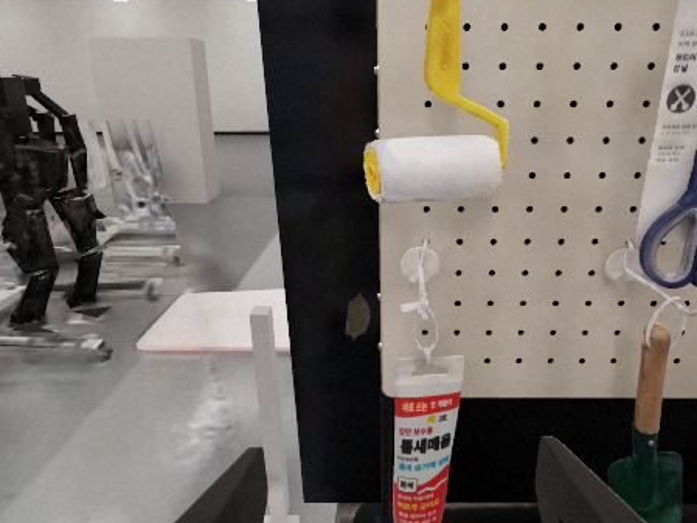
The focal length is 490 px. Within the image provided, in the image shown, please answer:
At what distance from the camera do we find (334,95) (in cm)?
44.5

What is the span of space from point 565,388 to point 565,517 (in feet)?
1.337

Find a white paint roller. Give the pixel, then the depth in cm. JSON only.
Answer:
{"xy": [478, 155], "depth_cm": 28.5}

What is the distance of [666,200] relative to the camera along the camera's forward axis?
29.9 centimetres

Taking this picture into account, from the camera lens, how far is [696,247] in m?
0.301

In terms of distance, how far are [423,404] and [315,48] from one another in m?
0.314

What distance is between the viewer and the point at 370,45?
0.421 meters

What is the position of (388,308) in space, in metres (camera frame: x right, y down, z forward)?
(0.039, 0.039, 0.442)

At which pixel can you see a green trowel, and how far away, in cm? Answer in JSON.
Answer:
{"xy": [660, 494], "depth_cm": 40.2}

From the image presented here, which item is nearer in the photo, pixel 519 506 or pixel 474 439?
pixel 474 439

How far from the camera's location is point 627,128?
361 mm

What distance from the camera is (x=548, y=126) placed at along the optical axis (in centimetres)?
36.7

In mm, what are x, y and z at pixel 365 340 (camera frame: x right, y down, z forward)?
(23, 87, 575)

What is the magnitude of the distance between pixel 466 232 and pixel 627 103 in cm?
16.5

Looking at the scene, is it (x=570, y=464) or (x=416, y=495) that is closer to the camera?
(x=570, y=464)

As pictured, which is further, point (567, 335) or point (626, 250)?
point (567, 335)

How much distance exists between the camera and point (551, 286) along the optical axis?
0.417 metres

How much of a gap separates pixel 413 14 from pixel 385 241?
0.604 feet

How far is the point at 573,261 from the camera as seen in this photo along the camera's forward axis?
1.334 feet
